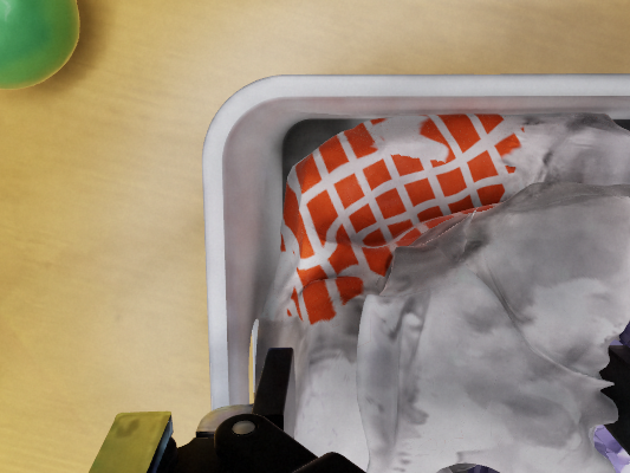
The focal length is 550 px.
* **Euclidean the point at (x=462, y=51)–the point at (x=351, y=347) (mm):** 202
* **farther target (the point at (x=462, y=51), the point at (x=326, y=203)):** point at (x=462, y=51)
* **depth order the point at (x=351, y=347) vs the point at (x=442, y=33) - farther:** point at (x=442, y=33)
